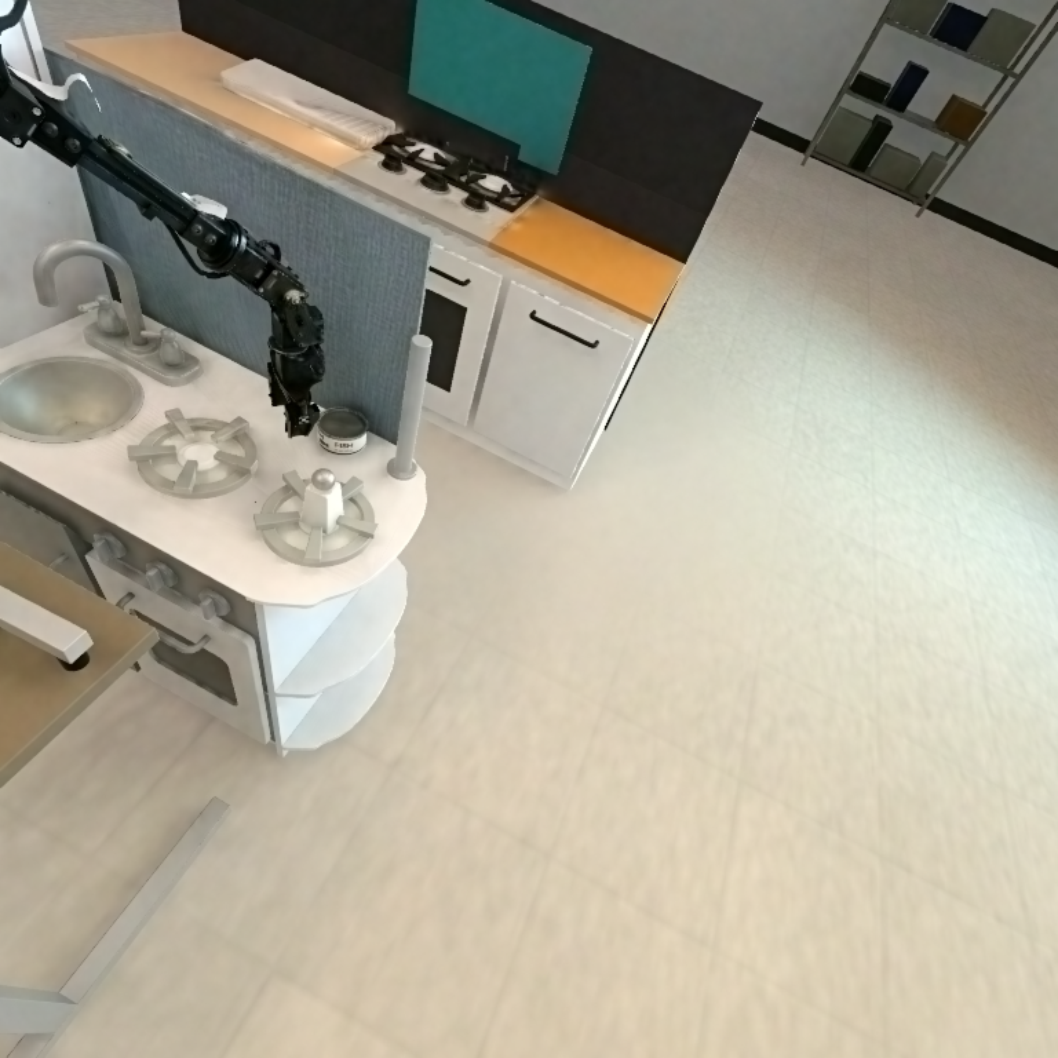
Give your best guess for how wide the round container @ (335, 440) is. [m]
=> Around 0.062m across.
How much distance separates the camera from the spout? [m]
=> I'd say 0.710m.
